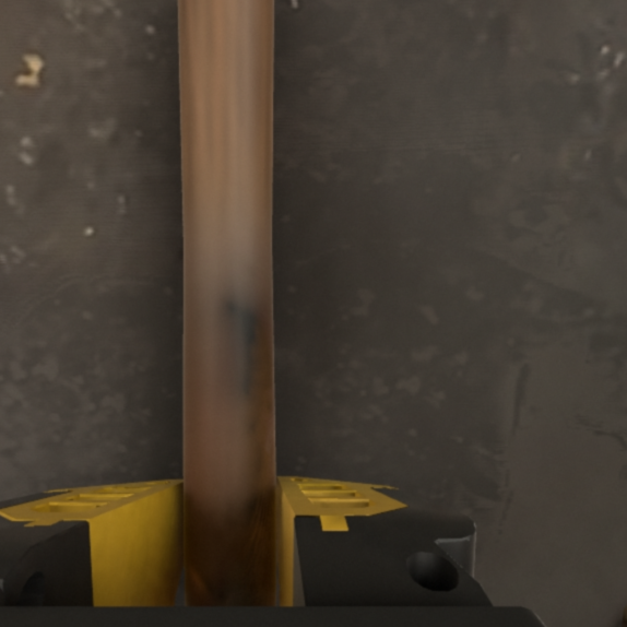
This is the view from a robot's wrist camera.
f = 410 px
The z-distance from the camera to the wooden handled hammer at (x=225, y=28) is 8cm.
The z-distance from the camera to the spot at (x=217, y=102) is 8cm.
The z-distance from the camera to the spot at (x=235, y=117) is 9cm.
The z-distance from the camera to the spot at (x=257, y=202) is 9cm.
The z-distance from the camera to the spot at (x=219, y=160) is 9cm.
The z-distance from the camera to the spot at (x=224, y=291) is 9cm.
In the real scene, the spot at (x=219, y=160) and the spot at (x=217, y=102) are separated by 1cm, point to point.
